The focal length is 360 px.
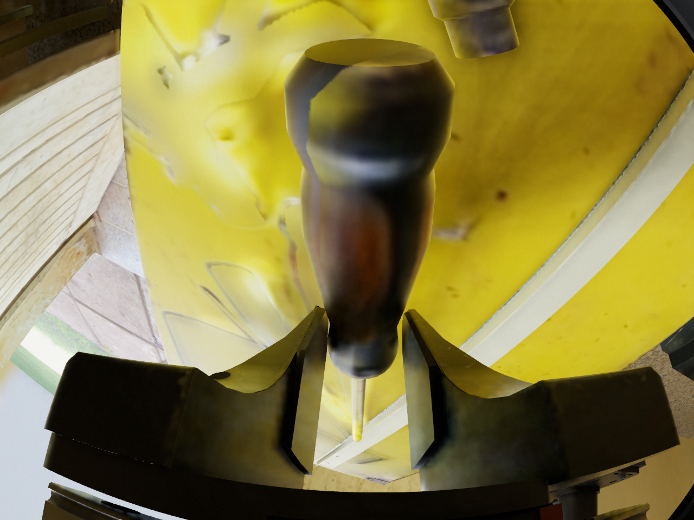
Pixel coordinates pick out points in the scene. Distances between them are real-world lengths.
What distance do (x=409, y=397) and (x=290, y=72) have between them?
113 millimetres

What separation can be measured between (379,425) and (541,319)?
21.7 cm

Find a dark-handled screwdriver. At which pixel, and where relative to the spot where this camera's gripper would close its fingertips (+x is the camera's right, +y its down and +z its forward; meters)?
(381, 184), offset (0.000, -0.035, -0.071)

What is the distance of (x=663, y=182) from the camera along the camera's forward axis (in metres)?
0.111

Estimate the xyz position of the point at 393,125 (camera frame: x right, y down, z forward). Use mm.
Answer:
(9, -25, 62)

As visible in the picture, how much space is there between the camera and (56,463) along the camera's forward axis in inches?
1.07

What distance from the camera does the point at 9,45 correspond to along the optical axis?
0.379 m

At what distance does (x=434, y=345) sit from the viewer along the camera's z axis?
0.102 m

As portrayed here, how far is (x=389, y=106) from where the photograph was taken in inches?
2.34

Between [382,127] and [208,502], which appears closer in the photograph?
[208,502]

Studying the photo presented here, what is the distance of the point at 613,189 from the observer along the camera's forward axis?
121mm

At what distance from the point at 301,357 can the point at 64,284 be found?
152.1cm

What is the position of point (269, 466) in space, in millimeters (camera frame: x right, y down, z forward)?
(-17, 44, 67)

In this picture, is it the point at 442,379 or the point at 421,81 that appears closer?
the point at 421,81

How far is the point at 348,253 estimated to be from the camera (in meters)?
0.088

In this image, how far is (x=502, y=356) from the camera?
0.702 feet

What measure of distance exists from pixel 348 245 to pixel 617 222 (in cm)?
13.2

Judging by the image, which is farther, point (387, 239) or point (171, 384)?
point (387, 239)

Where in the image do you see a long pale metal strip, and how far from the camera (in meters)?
(504,332), 0.198 meters
